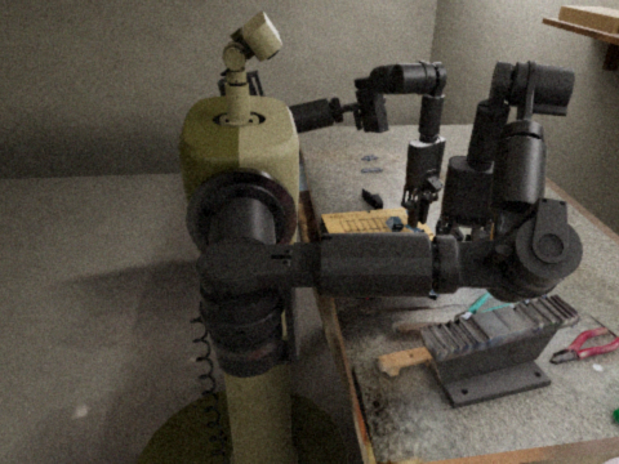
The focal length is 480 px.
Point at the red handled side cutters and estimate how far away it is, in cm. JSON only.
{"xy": [588, 334], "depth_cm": 89.8}
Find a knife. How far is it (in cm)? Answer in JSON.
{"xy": [397, 362], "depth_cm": 81.9}
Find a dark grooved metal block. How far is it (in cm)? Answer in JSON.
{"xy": [506, 342], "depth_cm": 74.5}
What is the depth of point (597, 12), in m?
1.67
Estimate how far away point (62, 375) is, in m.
2.04
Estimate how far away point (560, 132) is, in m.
2.18
